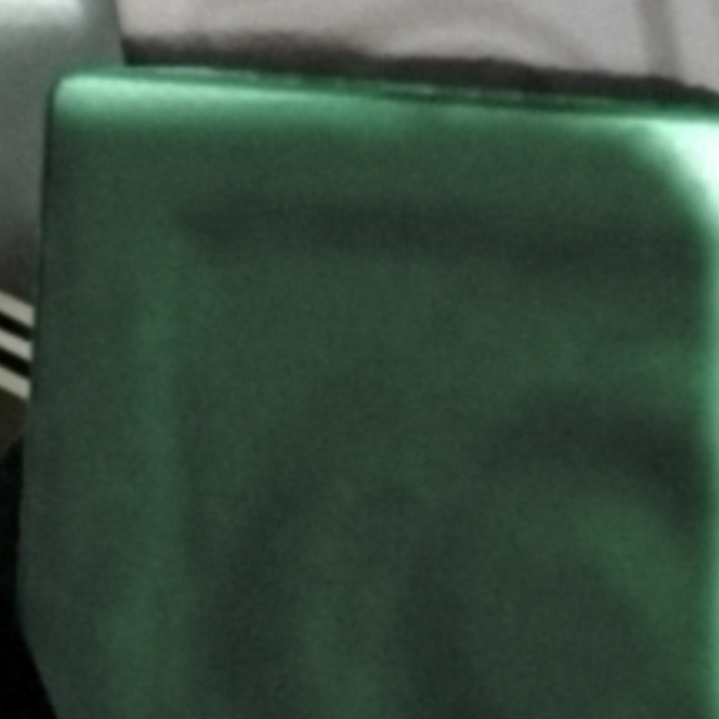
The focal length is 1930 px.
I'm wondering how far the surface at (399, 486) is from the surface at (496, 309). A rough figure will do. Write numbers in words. one centimetre
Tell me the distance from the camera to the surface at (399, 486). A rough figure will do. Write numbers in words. ten centimetres
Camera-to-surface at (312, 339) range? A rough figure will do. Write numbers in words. ten centimetres
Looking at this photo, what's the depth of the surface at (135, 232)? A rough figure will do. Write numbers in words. nine centimetres
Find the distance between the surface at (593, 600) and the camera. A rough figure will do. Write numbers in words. ten centimetres
